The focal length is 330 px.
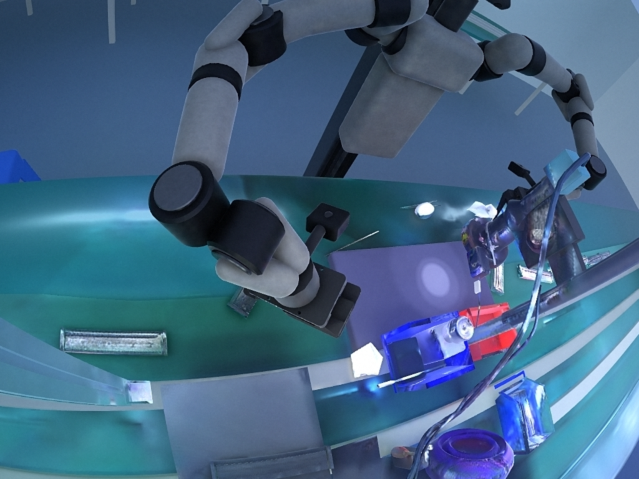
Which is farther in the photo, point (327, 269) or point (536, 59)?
point (536, 59)

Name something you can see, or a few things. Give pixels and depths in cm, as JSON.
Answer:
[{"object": "silver strip", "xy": [136, 344], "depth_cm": 43.9}, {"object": "thin cable", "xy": [458, 407], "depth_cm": 39.7}, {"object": "blue bin", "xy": [518, 431], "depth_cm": 51.0}]

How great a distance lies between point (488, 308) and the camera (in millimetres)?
606

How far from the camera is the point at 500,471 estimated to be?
1.184 feet

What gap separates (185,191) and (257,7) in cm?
28.1

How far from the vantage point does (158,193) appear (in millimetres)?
254

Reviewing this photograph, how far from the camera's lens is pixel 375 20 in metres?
0.43

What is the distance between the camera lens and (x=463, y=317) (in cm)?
50.9

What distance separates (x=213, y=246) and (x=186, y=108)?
154 mm

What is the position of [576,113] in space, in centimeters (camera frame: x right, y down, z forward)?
(63.8, -31.4, 59.8)

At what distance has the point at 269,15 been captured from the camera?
0.36 m

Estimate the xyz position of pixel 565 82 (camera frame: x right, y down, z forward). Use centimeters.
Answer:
(61.8, -39.5, 59.7)

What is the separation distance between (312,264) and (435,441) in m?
0.41

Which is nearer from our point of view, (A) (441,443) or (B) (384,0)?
(B) (384,0)

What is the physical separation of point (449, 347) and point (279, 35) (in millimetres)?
560

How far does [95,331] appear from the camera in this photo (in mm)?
424

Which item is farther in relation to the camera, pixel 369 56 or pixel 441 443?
pixel 369 56

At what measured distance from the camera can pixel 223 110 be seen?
12.19 inches
